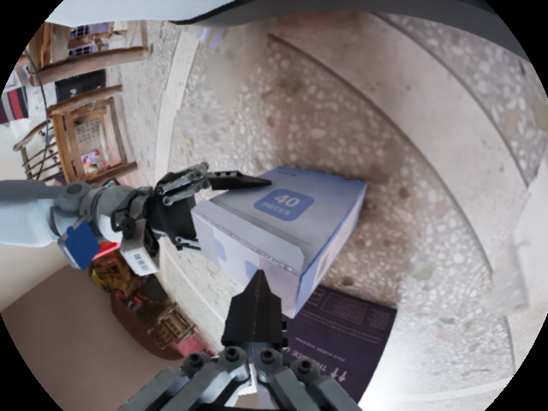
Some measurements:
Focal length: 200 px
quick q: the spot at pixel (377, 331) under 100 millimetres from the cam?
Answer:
nope
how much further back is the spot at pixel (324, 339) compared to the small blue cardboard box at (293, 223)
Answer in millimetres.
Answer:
69
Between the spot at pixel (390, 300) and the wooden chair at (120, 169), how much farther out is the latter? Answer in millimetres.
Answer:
383
